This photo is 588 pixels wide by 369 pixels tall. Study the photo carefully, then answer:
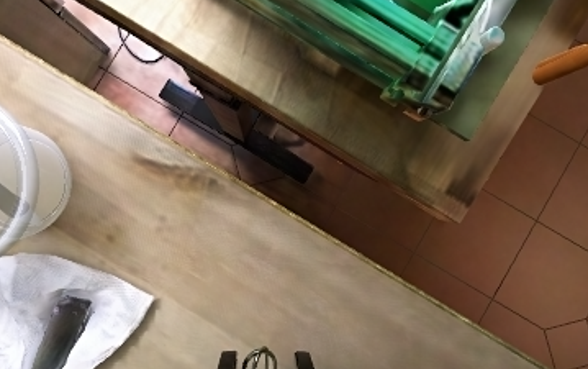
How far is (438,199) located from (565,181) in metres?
1.367

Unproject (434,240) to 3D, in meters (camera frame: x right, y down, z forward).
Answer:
(0.533, 0.213, 1.185)

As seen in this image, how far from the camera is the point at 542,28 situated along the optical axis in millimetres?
270

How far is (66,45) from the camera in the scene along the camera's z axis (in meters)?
0.789

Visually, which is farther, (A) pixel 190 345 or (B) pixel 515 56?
(B) pixel 515 56

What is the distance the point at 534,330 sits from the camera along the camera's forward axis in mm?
1247

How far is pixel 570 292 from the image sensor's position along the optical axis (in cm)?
126.6

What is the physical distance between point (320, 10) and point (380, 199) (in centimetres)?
101.9

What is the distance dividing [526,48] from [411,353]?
0.273 m

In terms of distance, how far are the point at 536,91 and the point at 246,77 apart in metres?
0.255

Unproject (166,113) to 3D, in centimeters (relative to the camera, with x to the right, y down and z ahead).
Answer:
(-52.4, -28.6, 102.0)

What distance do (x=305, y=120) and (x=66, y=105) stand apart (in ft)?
0.597

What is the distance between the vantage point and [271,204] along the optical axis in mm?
190

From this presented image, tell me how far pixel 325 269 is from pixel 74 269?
0.169 meters

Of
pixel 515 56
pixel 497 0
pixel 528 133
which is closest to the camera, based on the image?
pixel 497 0

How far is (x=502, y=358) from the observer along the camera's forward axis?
0.215 metres

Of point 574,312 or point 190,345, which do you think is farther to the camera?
point 574,312

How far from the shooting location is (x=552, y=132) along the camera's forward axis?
124.6 cm

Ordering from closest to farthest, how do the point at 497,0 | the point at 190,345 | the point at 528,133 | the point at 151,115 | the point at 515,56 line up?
1. the point at 190,345
2. the point at 497,0
3. the point at 515,56
4. the point at 151,115
5. the point at 528,133

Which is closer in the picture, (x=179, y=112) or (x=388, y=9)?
(x=388, y=9)

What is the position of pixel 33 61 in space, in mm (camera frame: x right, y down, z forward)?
(-184, -87, 164)

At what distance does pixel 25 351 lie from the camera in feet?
0.523

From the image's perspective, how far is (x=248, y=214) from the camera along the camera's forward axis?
0.616 ft
